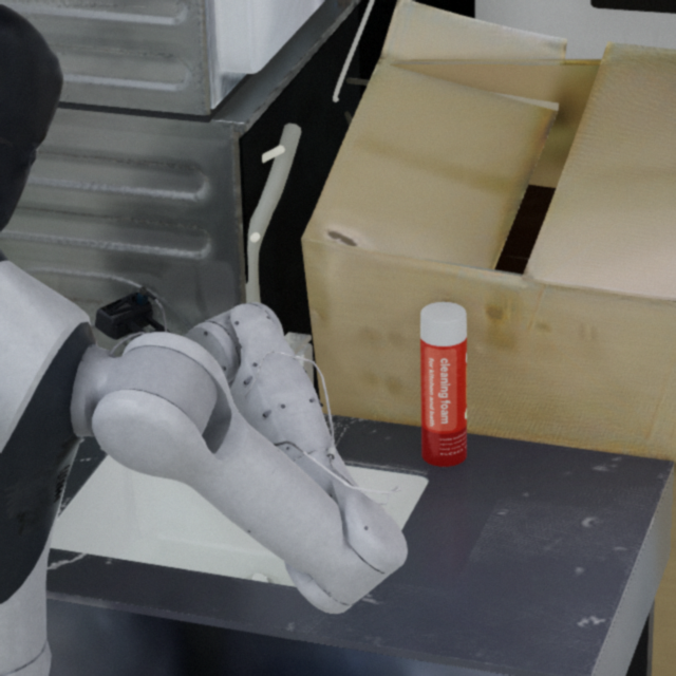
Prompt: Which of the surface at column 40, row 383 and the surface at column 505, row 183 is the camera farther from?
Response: the surface at column 505, row 183

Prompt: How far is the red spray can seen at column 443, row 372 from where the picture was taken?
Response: 312 centimetres

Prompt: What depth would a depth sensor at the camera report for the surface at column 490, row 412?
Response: 324 centimetres

